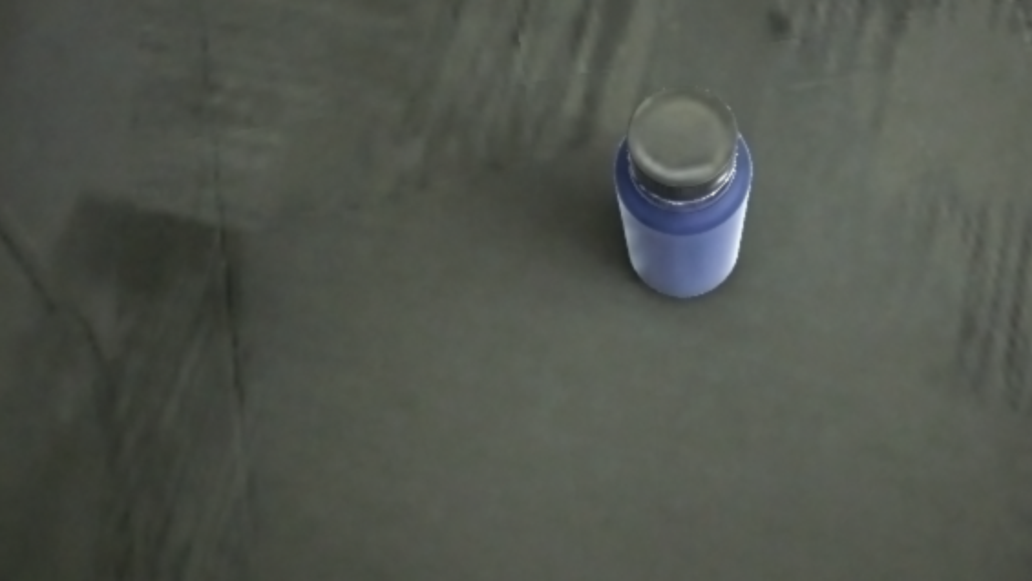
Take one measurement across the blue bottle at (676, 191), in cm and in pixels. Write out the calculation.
True size ≈ 8.6 cm
Edges: (619, 203), (750, 177)
Apparent size = √((750 - 619)² + (203 - 177)²) = 134 px
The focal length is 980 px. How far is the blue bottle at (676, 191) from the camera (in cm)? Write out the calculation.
Depth = focal length × true size / apparent size = 980 × 8.6 / 134 = 62.9 cm
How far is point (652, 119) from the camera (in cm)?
59.6
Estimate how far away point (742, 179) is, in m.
0.631
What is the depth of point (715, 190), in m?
0.606
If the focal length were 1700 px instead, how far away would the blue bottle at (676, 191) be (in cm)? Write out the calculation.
Depth = focal length × true size / apparent size = 1700 × 8.6 / 134 = 109.1 cm
